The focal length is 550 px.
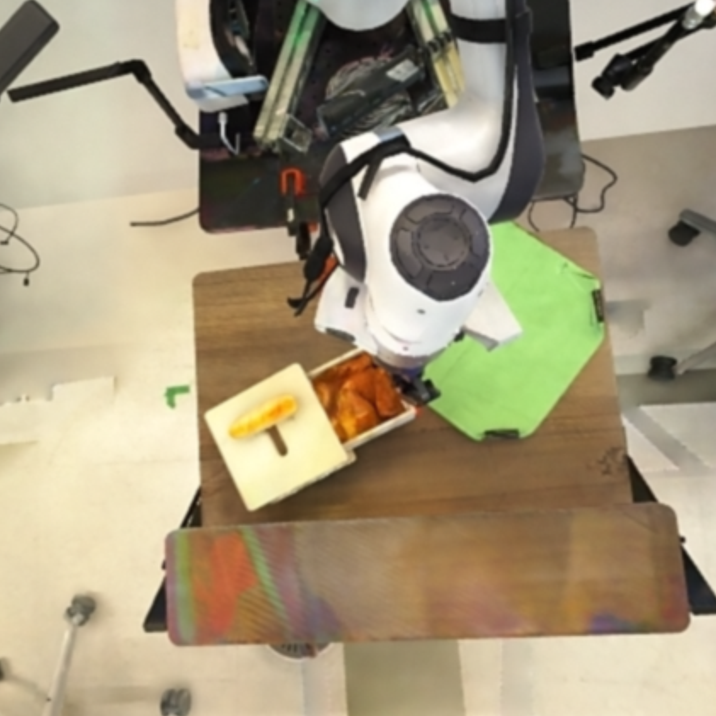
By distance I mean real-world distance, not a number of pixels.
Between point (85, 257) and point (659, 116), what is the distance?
1.739m

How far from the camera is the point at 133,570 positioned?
1.517 meters

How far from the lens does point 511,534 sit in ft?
2.161

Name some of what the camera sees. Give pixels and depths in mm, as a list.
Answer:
- yellow bread roll (262, 419): 708 mm
- wooden box (266, 454): 722 mm

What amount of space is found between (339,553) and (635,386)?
1122 mm

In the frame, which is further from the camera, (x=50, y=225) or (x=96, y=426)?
(x=50, y=225)

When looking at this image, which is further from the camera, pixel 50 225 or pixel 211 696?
pixel 50 225

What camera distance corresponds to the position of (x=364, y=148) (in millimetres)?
427

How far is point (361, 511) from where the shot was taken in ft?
2.641

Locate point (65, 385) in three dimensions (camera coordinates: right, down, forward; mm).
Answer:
(-898, 86, 1651)

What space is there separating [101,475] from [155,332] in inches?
17.86

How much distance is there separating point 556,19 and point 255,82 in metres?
0.486

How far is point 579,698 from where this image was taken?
4.419 ft

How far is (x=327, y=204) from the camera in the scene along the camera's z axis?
0.434 m

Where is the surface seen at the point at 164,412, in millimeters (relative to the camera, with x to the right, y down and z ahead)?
(-576, 164, 1603)

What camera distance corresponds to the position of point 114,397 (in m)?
1.627

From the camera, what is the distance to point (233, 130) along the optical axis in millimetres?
936

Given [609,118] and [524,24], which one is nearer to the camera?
[524,24]
